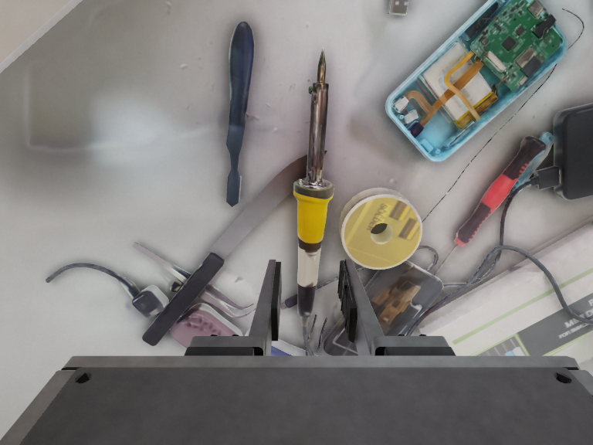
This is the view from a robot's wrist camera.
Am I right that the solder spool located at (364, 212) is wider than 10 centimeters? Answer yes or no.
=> no
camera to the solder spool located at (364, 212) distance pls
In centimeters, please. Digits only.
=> 29.9
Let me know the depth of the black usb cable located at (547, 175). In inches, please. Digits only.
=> 11.8
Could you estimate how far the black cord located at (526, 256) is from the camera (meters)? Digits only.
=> 0.320
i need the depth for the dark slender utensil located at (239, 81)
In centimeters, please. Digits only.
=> 27.1
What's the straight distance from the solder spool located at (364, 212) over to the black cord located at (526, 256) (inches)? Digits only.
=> 5.7
